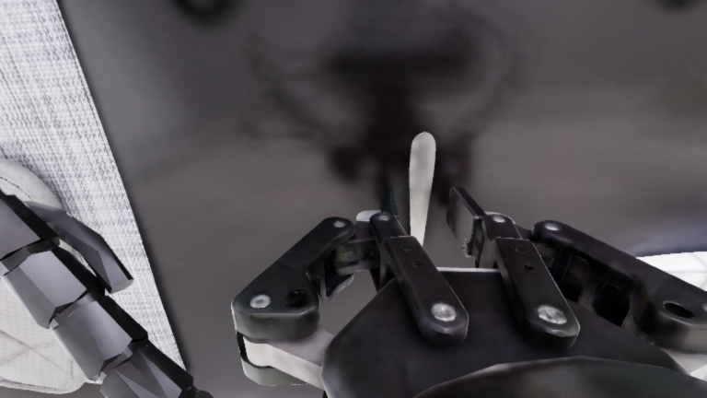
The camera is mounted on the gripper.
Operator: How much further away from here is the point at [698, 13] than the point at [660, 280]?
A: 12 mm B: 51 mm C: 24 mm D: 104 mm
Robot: B
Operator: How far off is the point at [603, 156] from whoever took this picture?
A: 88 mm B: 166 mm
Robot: B
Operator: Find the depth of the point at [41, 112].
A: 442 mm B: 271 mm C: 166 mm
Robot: C
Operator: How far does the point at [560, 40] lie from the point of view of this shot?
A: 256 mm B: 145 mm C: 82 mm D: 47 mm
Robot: B
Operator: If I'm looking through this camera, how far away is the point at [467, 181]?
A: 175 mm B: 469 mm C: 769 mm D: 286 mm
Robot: A
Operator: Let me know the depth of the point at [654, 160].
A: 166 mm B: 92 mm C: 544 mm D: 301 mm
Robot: A
